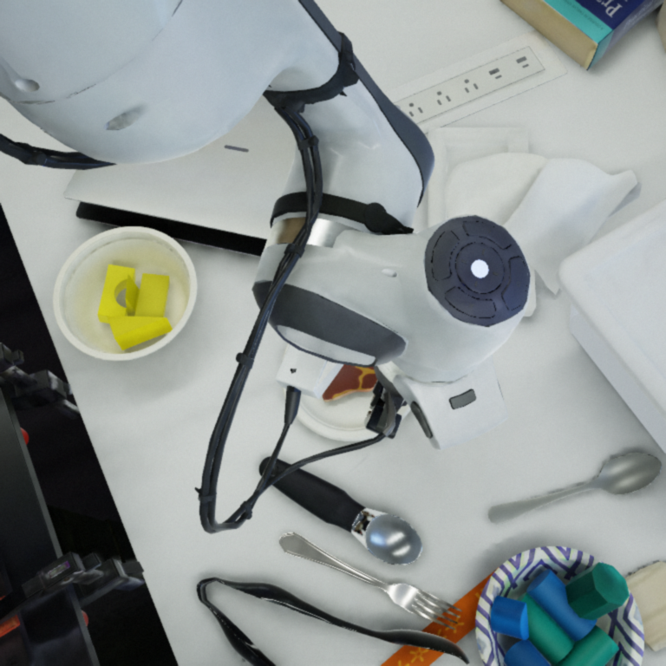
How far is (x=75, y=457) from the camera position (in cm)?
158.3

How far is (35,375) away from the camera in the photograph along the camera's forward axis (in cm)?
73.5

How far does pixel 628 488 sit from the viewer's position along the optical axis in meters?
0.76

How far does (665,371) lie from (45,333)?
136.5cm

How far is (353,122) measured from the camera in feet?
1.60

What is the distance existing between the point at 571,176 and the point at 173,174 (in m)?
0.45

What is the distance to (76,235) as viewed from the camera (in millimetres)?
905

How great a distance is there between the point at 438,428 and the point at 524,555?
0.718 ft

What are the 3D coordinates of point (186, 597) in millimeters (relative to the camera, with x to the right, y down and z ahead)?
(-146, 263, 758)

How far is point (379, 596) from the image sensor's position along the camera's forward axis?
0.75m

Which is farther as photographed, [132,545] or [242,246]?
[242,246]

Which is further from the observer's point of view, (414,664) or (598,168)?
(598,168)

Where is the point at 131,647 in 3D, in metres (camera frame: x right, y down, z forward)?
(-0.383, 0.598, 1.450)

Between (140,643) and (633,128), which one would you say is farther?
(140,643)

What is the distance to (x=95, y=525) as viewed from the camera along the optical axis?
106.3cm

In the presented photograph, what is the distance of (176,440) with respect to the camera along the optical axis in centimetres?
81.3

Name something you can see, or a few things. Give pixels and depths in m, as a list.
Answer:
- yellow wedge block (158, 326): 0.831 m
- blue block (555, 606): 0.701 m
- silver spoon (633, 478): 0.766 m
- white strip (488, 75): 0.947 m

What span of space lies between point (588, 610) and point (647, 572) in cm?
9.2
